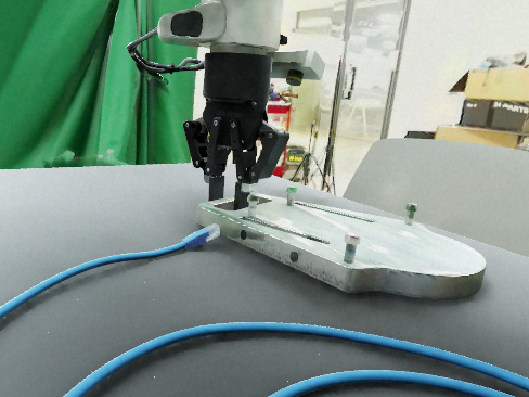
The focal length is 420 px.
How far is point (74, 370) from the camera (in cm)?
22.6
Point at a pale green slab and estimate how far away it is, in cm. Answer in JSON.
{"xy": [402, 257], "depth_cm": 35.9}
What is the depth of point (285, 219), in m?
0.444
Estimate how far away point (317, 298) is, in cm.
32.5
